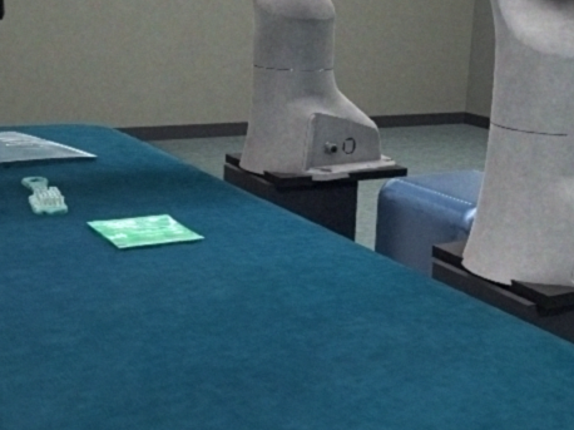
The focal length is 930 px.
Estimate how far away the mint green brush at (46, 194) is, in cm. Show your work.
Physical size ~ 3.5 cm
Edges: (28, 201), (58, 190)
Apparent size = sqrt((58 - 28)**2 + (201 - 190)**2) = 32 px
Distance from the camera = focal length * physical size / apparent size = 930 * 3.5 / 32 = 101.7 cm
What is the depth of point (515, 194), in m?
0.846
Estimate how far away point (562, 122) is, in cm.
81.8
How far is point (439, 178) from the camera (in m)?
1.215
